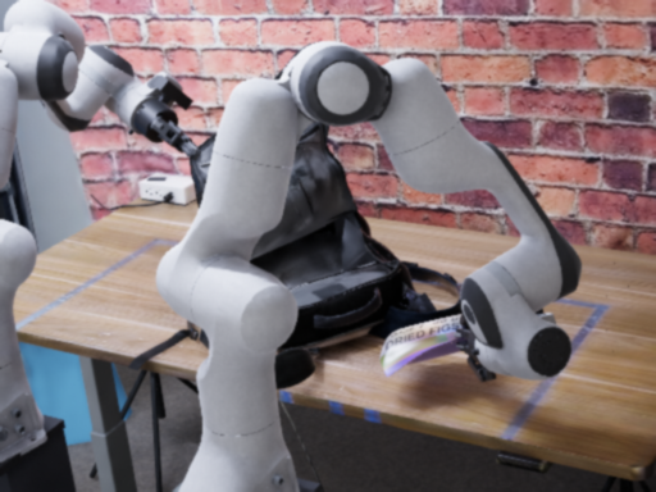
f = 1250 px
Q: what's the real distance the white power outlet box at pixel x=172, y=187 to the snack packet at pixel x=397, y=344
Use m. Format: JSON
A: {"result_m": 1.10}
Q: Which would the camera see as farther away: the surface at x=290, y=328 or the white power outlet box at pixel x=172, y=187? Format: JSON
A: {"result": "white power outlet box at pixel x=172, y=187"}
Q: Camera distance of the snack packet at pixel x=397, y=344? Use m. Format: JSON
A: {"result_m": 2.07}
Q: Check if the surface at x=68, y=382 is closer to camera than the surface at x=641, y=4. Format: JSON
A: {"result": false}
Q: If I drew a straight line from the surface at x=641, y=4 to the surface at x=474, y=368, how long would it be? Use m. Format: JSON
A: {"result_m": 0.84}
